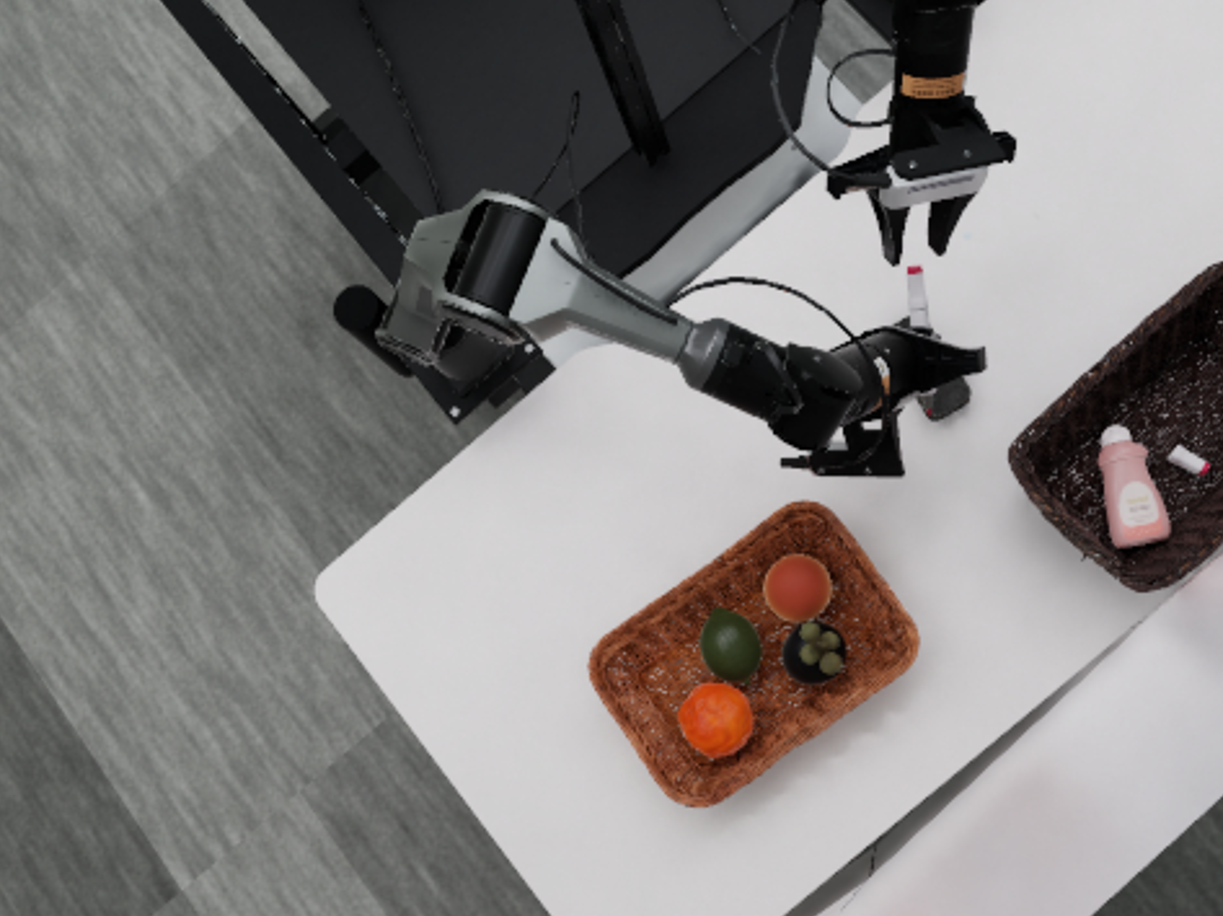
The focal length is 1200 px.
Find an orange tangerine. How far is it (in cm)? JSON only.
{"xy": [704, 728], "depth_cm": 116.4}
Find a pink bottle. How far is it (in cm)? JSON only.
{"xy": [1126, 479], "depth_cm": 116.5}
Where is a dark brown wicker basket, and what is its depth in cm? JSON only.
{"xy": [1164, 342], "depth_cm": 116.9}
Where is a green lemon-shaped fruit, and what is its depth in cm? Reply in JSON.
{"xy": [720, 650], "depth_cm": 117.4}
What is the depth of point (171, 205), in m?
2.304
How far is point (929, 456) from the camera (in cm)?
124.4
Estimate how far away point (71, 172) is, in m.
2.352
